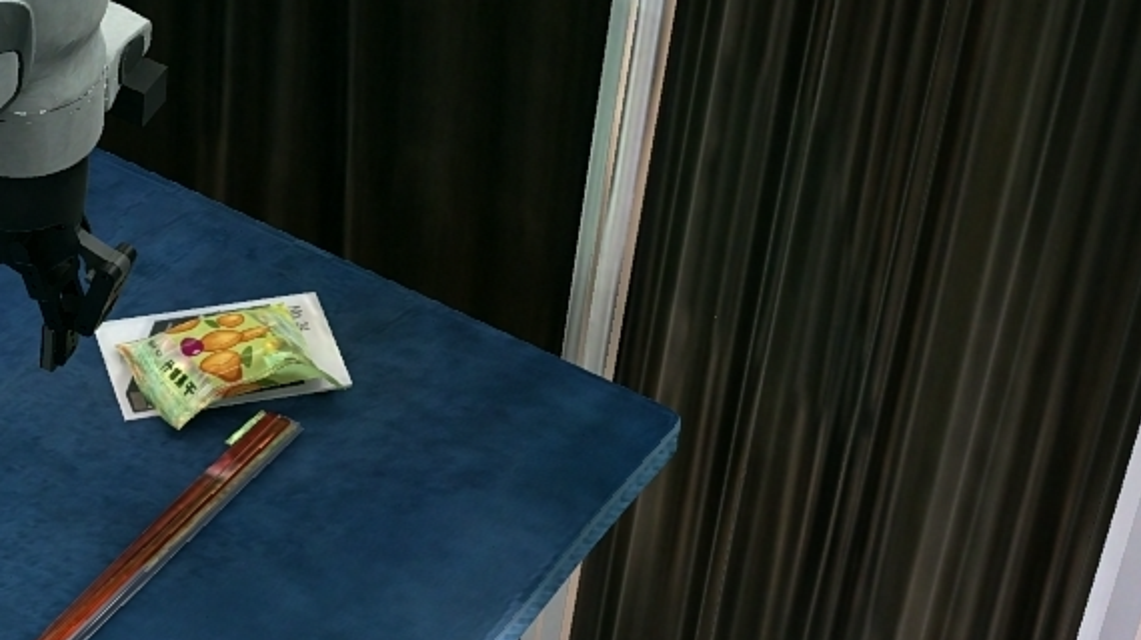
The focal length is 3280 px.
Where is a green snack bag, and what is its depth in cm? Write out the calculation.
Position in the image: (277, 345)
Opposite edges: (138, 386), (308, 345)
Apparent size = √((308 − 138)² + (386 − 345)²) = 175 px
Actual size ≈ 10.6 cm
Distance from the camera = focal length × actual size ÷ apparent size = 3280 × 10.6 ÷ 175 = 198.7 cm
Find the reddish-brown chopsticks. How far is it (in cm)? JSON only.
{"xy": [159, 533], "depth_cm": 184.5}
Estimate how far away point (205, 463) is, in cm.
190.4
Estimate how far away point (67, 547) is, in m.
1.839
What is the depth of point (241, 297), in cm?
202.1
